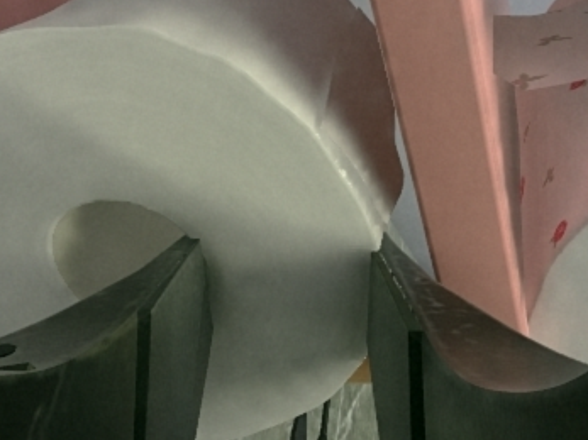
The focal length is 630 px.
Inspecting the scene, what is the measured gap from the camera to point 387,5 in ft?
0.334

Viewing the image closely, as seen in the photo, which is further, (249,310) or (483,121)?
(249,310)

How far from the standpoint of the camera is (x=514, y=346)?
0.078m

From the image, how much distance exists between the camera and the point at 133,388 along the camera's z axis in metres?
0.089

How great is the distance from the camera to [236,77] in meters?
0.112

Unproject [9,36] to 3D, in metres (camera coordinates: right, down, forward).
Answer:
(-0.052, -0.034, 0.114)

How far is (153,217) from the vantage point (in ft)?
0.602

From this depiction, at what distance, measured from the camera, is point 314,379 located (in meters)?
0.147

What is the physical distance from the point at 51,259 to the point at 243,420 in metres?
0.060

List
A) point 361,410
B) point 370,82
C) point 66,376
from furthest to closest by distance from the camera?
point 361,410, point 370,82, point 66,376

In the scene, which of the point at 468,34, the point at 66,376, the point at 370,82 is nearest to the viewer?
the point at 66,376

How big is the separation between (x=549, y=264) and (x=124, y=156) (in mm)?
85

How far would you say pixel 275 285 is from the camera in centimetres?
13.4

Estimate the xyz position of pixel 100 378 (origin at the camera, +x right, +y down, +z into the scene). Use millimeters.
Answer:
(-23, 19, 77)

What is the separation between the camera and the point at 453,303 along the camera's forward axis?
0.094 meters

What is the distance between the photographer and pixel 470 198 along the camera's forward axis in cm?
11.6

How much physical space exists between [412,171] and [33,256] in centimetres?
8.6

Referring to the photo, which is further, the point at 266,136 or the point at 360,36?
the point at 360,36

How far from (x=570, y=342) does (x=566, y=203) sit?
31 mm

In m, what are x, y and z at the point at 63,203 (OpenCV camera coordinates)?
(-0.048, -0.003, 0.131)

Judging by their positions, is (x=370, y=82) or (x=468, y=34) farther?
(x=370, y=82)

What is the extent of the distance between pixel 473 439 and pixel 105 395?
44 millimetres

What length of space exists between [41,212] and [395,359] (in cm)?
8.1
